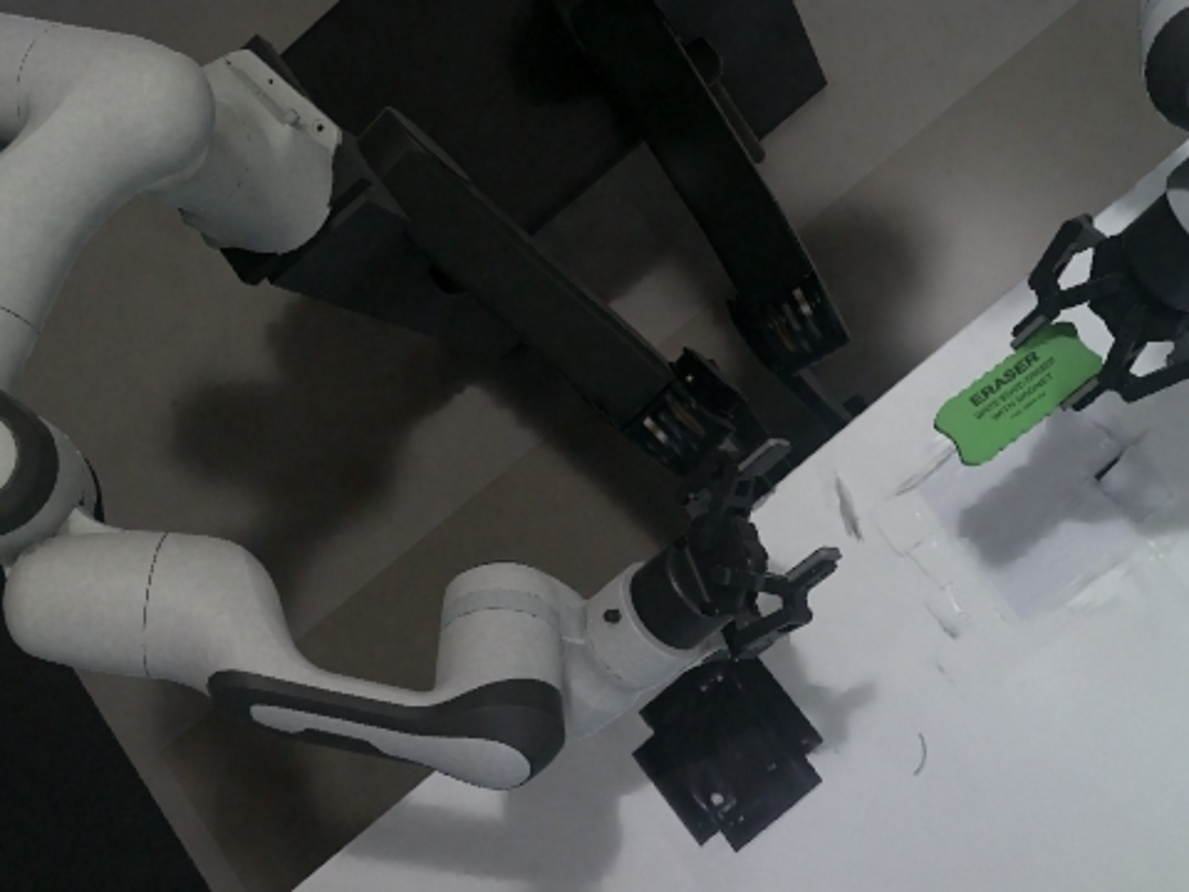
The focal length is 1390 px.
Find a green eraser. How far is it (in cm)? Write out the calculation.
Location: (1058, 355)
Endpoints: (954, 442), (1083, 341)
Apparent span = √((1083 - 954)² + (442 - 341)²) = 164 px
Actual span ≈ 11.8 cm
Depth = focal length · actual span / apparent span = 1390 · 11.8 / 164 = 100.0 cm
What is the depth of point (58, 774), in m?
2.296
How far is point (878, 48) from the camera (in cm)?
202.7
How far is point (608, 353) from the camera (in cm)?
152.6
